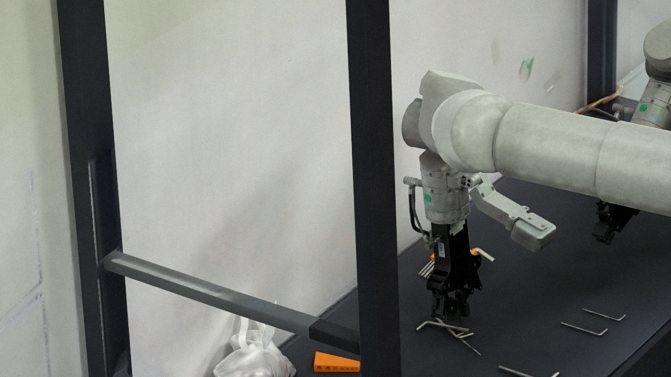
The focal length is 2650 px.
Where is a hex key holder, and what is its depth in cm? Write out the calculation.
Position in the image: (324, 358)
Edges: (314, 361), (359, 361)
Size in pixels = 359 − 314 = 45 px
Real size ≈ 5.6 cm
Depth = focal length × real size ÷ size in pixels = 2650 × 5.6 ÷ 45 = 329.8 cm
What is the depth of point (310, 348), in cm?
337.0
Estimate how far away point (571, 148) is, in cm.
285.4
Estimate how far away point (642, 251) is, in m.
3.56
